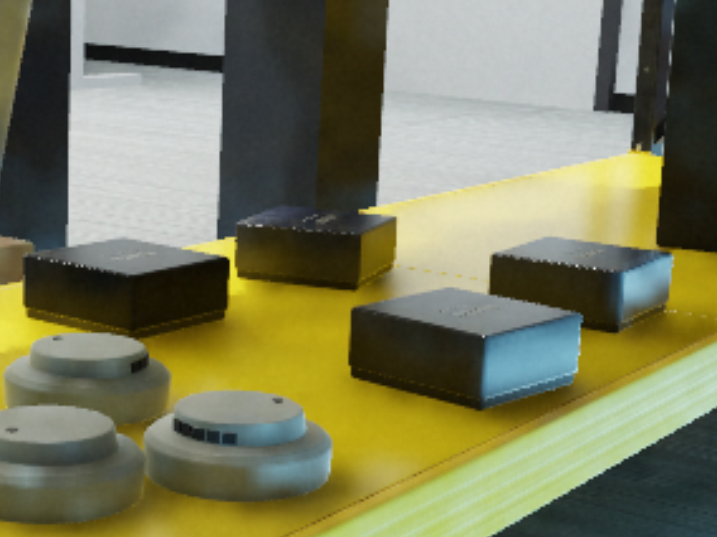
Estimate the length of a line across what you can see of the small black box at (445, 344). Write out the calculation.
Actual size ≈ 14.6 cm
Edges: (351, 326), (575, 370)
Apparent size = √((575 - 351)² + (370 - 326)²) = 228 px
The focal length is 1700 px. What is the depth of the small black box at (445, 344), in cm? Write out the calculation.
Distance from the camera = focal length · actual size / apparent size = 1700 · 14.6 / 228 = 108.9 cm
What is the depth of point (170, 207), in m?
3.144
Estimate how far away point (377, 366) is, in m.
1.063
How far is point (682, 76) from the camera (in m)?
1.554
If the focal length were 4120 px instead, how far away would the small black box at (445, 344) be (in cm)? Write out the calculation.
Distance from the camera = focal length · actual size / apparent size = 4120 · 14.6 / 228 = 263.8 cm
